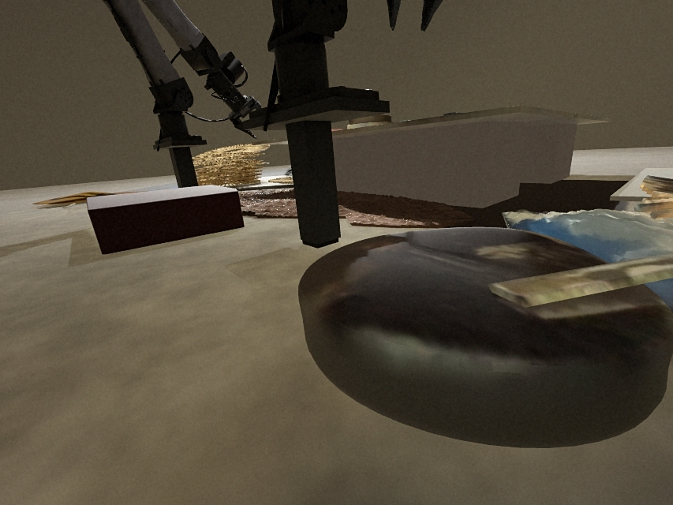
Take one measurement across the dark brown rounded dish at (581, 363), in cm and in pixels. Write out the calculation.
Real span ~ 16.3 cm
Edge pixels: (299, 303), (668, 364)
Apparent span = sqrt((668 - 299)**2 + (364 - 303)**2) = 374 px
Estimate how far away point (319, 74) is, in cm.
35.8
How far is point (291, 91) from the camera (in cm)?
35.6
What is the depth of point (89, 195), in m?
1.157
